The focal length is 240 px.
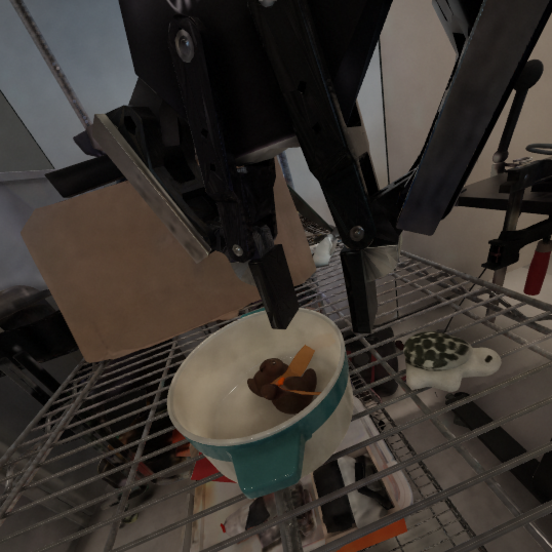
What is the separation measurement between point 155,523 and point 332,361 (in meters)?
1.049

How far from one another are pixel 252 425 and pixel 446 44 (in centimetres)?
135.8

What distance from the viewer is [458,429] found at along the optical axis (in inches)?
26.79

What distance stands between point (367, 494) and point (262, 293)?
1.531ft

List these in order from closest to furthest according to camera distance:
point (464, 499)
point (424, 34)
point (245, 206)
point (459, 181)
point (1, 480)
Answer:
point (459, 181)
point (245, 206)
point (1, 480)
point (464, 499)
point (424, 34)

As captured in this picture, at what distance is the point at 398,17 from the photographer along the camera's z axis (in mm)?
921

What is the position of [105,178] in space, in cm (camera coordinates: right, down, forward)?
(-24.5, -13.1, 40.8)

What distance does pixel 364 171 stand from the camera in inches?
3.61

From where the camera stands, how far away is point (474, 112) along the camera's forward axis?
0.178ft

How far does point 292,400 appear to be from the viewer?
15.9cm

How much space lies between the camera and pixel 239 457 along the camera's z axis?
0.342 feet

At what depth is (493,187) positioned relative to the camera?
422 millimetres

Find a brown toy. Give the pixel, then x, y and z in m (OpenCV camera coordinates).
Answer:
[284,393], at (0.008, 0.091, 0.168)

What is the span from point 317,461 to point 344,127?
0.158 metres

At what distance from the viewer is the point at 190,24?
0.242 feet

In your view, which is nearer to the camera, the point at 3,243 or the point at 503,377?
the point at 3,243

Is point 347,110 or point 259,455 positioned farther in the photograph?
point 259,455

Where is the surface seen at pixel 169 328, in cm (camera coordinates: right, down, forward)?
(-15.4, 8.7, 36.5)
